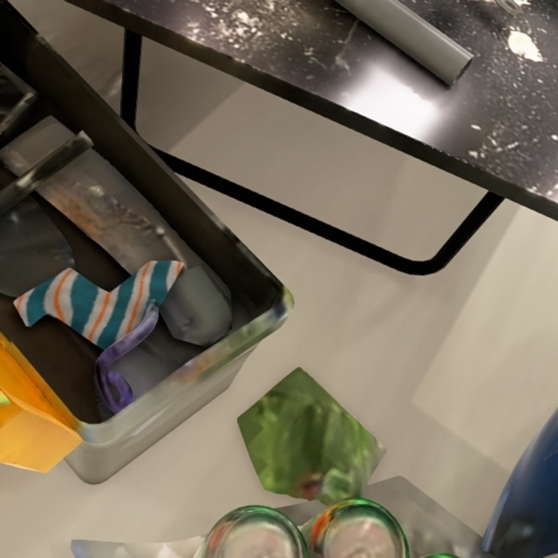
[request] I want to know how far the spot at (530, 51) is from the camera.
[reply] 0.572 m
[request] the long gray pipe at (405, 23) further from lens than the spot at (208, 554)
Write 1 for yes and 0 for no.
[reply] 1
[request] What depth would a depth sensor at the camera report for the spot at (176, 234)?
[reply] 0.530 m
